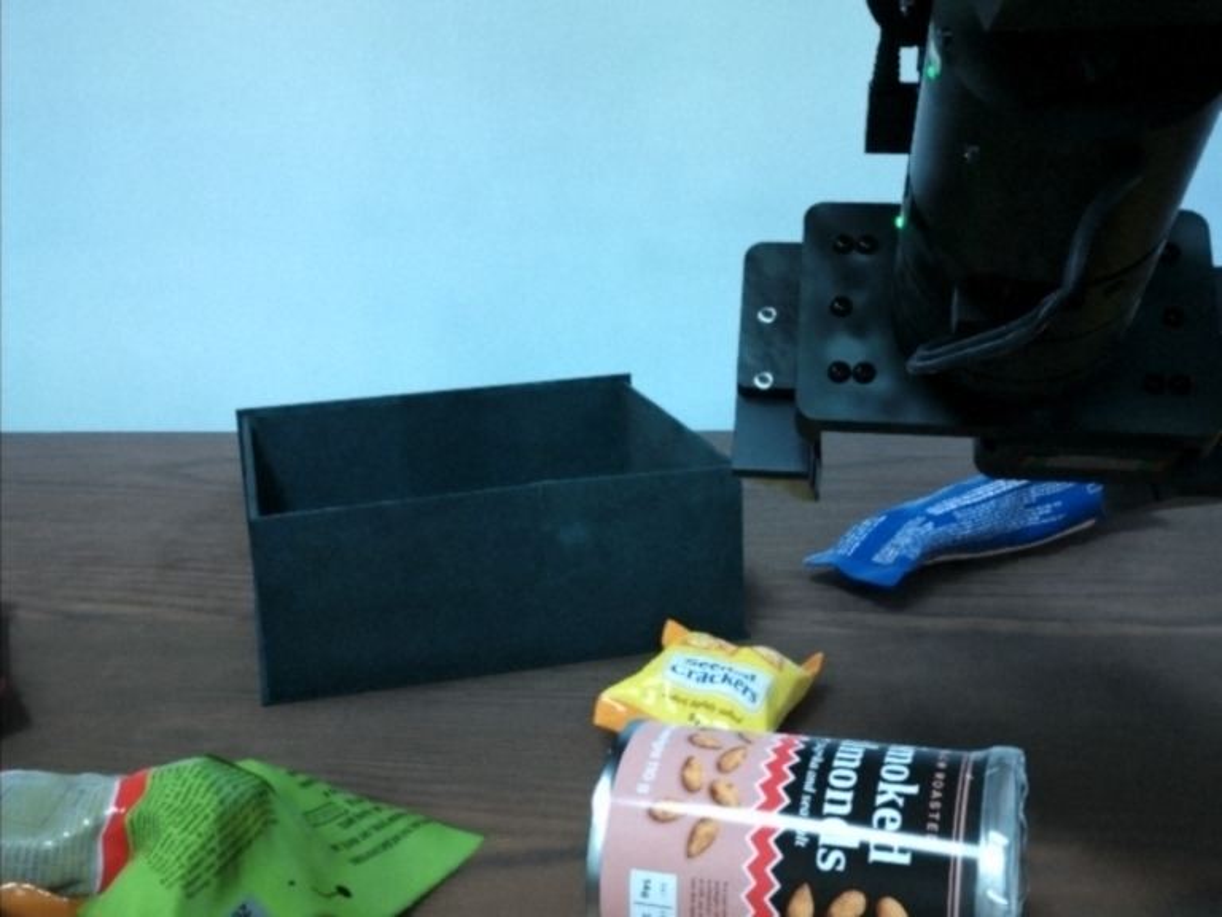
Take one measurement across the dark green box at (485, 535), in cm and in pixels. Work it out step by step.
Physical size ≈ 19.6 cm
Edges: (251, 557), (742, 512)
Size in the image = √((742 - 251)² + (557 - 512)²) = 493 px
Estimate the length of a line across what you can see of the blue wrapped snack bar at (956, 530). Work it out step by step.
Physical size ≈ 3.3 cm
Edges: (944, 488), (964, 558)
Size in the image = √((964 - 944)² + (558 - 488)²) = 73 px
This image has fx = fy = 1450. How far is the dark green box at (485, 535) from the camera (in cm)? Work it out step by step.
Distance = focal length · physical size / size in the image = 1450 · 19.6 / 493 = 57.6 cm
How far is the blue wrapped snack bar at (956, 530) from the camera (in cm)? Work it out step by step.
Distance = focal length · physical size / size in the image = 1450 · 3.3 / 73 = 65.5 cm
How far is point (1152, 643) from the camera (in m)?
0.590
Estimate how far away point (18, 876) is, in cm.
38.2
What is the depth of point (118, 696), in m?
0.579
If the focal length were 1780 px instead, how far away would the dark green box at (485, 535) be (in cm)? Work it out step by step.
Distance = focal length · physical size / size in the image = 1780 · 19.6 / 493 = 70.8 cm
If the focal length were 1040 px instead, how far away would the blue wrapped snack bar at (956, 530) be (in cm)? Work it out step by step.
Distance = focal length · physical size / size in the image = 1040 · 3.3 / 73 = 47.0 cm
